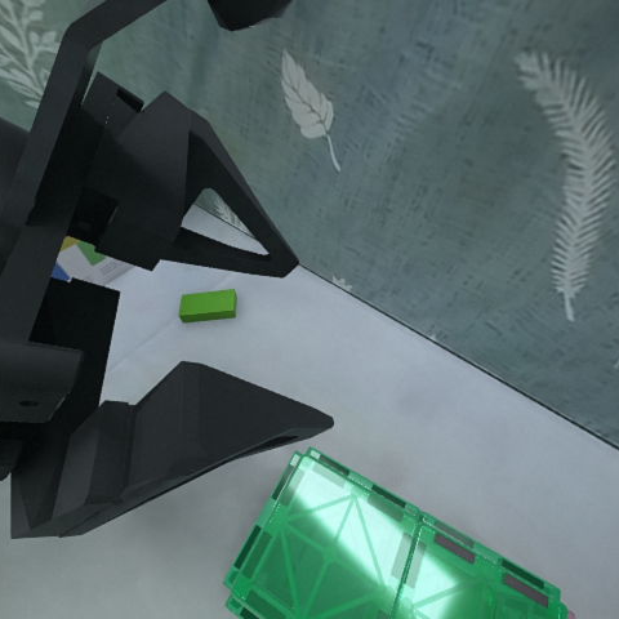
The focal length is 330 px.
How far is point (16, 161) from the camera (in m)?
0.07
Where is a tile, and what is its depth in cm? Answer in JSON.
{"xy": [363, 550], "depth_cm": 17.1}
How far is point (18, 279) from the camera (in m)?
0.05
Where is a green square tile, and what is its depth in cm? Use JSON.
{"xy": [517, 573], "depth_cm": 17.1}
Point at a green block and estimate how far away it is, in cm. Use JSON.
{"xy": [192, 304], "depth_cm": 35.7}
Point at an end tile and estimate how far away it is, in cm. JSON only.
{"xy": [253, 534], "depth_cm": 18.0}
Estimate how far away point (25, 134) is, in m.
0.07
